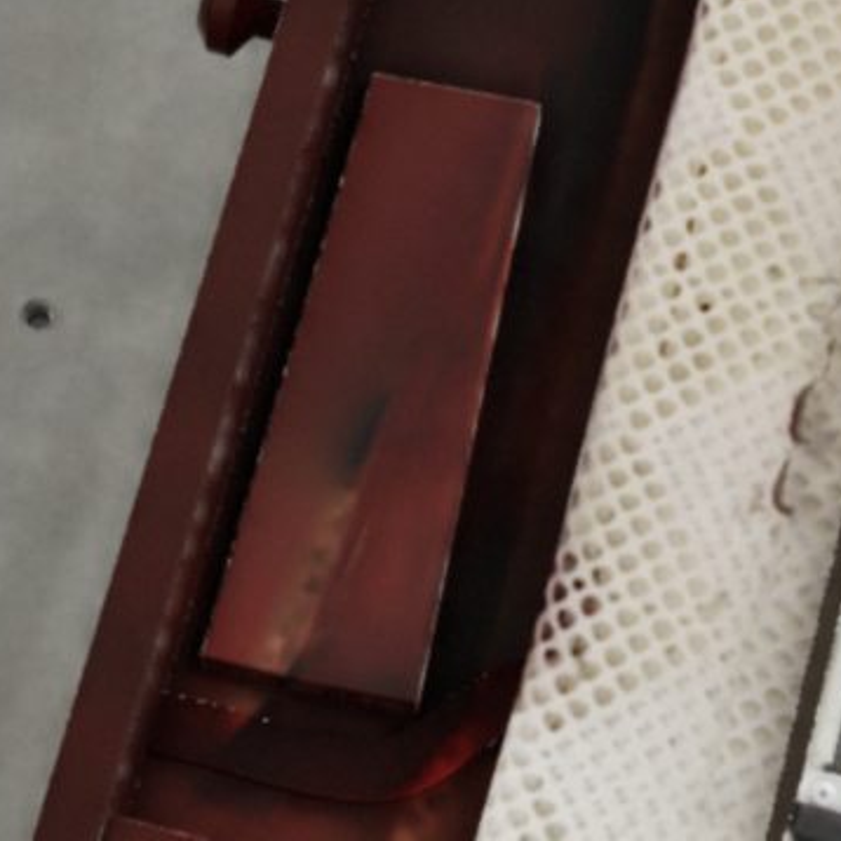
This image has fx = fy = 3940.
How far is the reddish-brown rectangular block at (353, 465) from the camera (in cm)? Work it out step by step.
Real size ≈ 17.1 cm
Opposite edges: (306, 692), (433, 85)
Size in pixels = √((433 − 306)² + (692 − 85)²) = 620 px
Depth = focal length × real size / size in pixels = 3940 × 17.1 / 620 = 108.7 cm
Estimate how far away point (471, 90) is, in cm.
108.0
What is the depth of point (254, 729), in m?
1.020
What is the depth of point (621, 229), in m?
1.069
